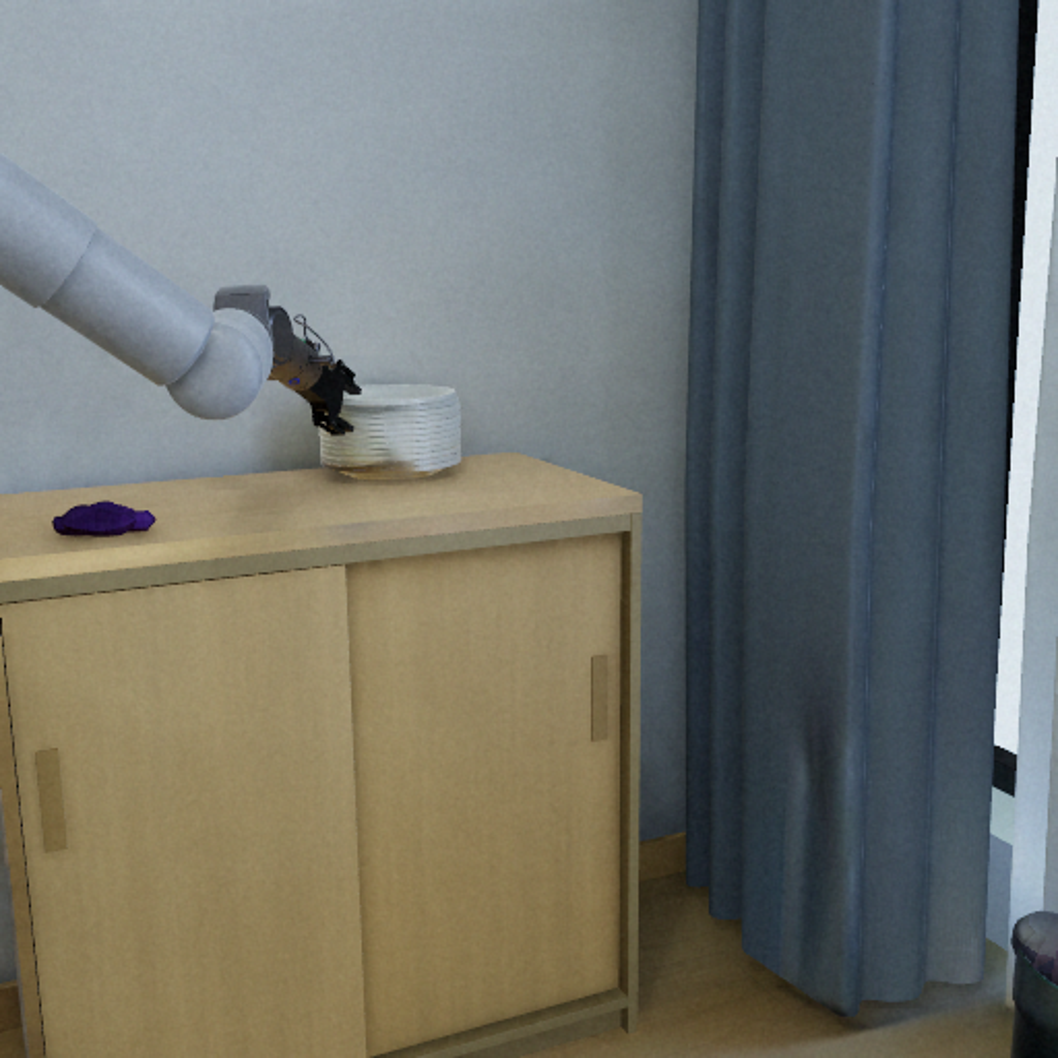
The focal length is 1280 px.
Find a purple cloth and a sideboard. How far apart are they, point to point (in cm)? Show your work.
Purple cloth: at (106, 519), depth ≈ 143.8 cm
Sideboard: at (215, 858), depth ≈ 151.5 cm
Gap in the image plane ≈ 41.5 cm
Depth gap = 151.5 − 143.8 = 7.7 cm
Distance = √(gap in the image plane² + depth gap²) = √(41.5² + 7.7²) = 42.2 cm
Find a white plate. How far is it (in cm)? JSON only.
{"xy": [377, 393], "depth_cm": 188.0}
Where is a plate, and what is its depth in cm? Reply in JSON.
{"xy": [377, 474], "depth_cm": 175.7}
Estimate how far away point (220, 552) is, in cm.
144.3
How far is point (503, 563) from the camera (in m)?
1.624
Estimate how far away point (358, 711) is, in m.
1.578
